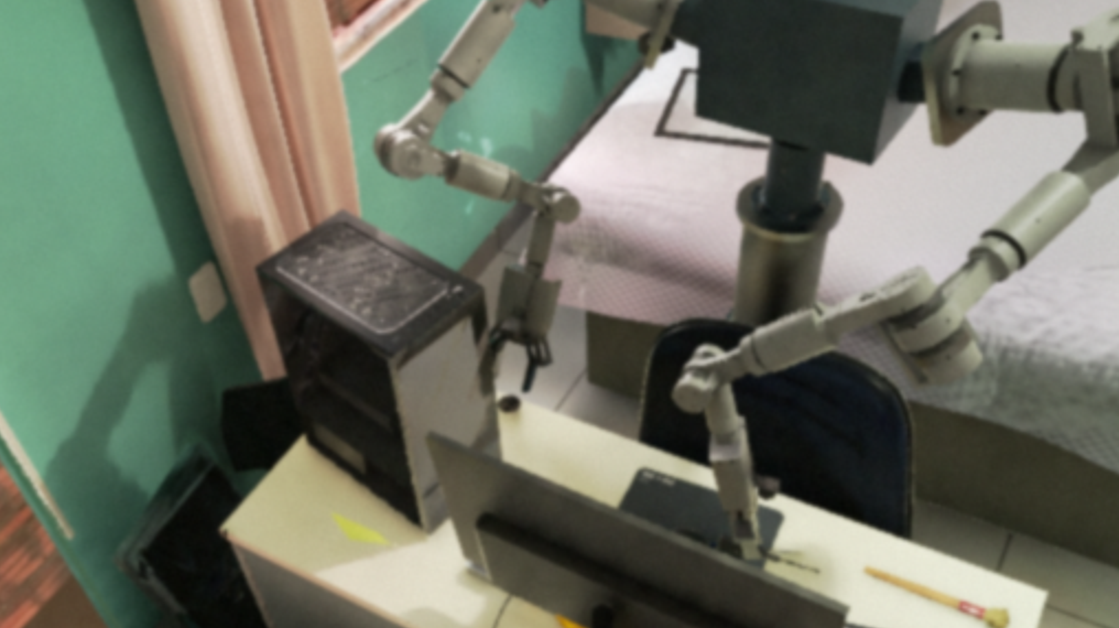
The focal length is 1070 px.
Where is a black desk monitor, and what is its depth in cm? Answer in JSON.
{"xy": [642, 582], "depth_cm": 132.7}
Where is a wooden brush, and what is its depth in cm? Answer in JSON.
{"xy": [1001, 615], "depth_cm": 153.4}
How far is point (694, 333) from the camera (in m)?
1.722
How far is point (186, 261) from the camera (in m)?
2.166
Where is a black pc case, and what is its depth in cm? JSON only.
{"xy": [426, 338], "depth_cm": 147.8}
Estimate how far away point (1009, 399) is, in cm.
209.2
